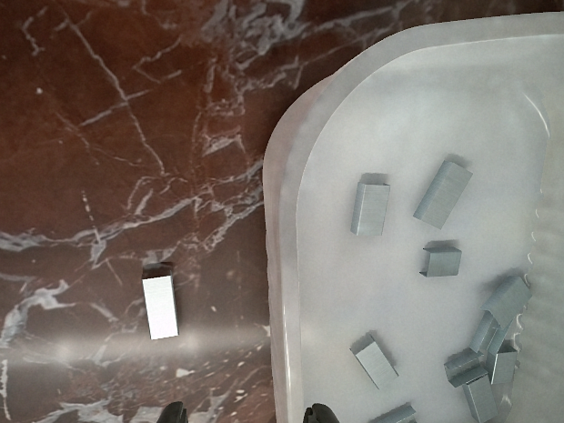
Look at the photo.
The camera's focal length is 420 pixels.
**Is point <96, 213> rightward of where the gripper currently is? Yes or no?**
no

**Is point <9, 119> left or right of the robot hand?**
left

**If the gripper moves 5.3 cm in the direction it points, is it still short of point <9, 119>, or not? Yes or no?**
yes

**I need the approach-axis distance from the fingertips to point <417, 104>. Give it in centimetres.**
12.1 cm

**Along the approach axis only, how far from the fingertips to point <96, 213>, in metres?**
0.091 m

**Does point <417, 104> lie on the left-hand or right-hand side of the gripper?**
right

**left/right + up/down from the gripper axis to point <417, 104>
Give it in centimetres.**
7.8 cm right; 4.5 cm up

